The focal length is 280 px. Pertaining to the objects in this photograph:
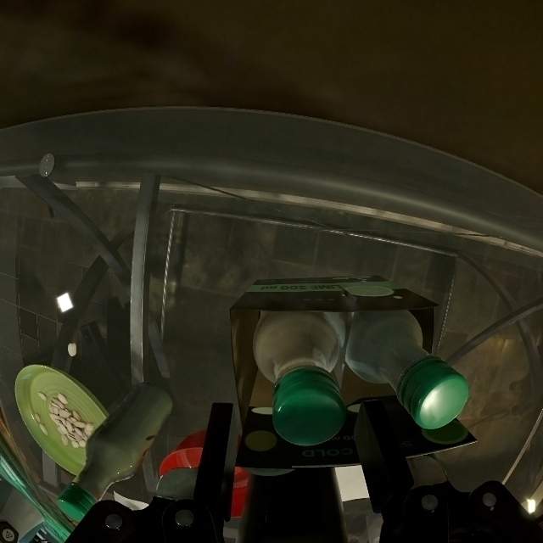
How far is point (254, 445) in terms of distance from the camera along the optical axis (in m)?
0.10

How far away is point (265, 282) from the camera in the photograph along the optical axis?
0.739 feet

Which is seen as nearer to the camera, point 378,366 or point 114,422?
point 378,366

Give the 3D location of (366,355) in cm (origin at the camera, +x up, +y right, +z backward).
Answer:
(-4.4, 4.9, -13.6)

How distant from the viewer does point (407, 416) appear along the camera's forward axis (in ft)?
0.38

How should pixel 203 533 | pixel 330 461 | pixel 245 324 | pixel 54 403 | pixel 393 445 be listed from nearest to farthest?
pixel 203 533, pixel 393 445, pixel 330 461, pixel 245 324, pixel 54 403

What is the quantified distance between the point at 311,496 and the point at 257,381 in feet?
0.24

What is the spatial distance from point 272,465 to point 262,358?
5.8 centimetres

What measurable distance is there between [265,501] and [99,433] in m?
0.14

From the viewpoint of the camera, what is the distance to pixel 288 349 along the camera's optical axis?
123 millimetres

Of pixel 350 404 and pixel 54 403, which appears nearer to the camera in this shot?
pixel 350 404

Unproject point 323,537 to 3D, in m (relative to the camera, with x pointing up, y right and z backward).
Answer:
(-0.115, 0.022, -0.082)

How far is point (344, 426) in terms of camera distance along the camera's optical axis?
0.374 feet

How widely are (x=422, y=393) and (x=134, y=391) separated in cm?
25.3

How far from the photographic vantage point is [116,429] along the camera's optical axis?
173 mm

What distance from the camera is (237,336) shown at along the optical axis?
0.502 ft

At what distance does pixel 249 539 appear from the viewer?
3.26 inches
